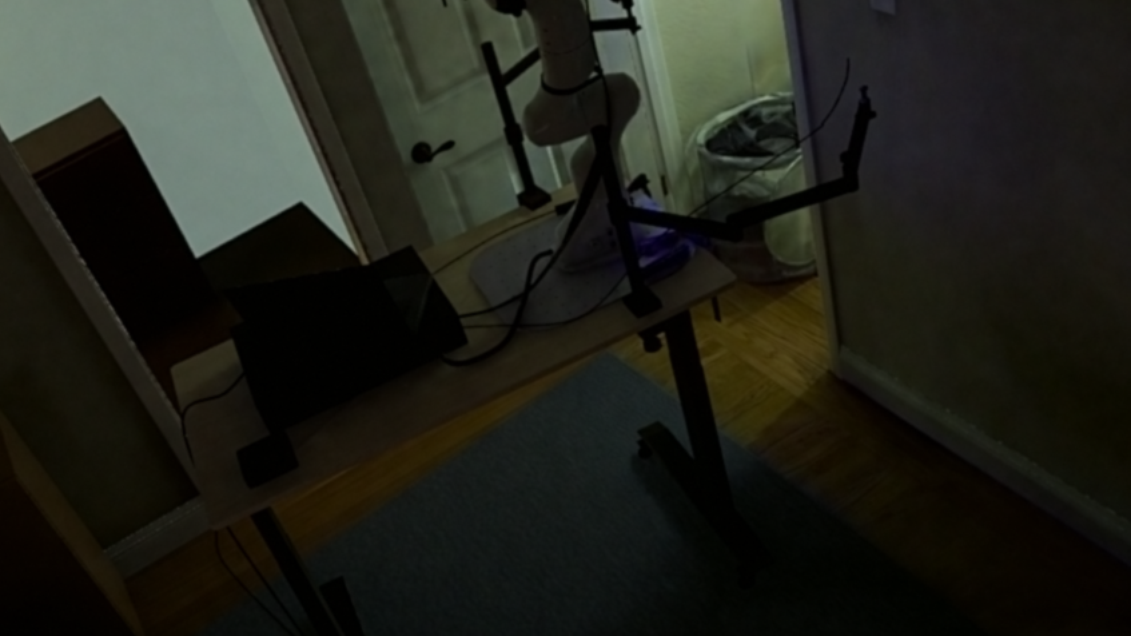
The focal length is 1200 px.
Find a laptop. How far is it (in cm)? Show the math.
Position in the image: (373, 302)
Edges: (245, 323), (427, 296)
Apparent size = √((427 - 245)² + (323 - 296)²) = 184 px
Real size ≈ 40.3 cm
Distance = focal length · real size / apparent size = 1200 · 40.3 / 184 = 262.8 cm
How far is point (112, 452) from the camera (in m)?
3.73
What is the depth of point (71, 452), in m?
3.66
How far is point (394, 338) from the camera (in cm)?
256.8
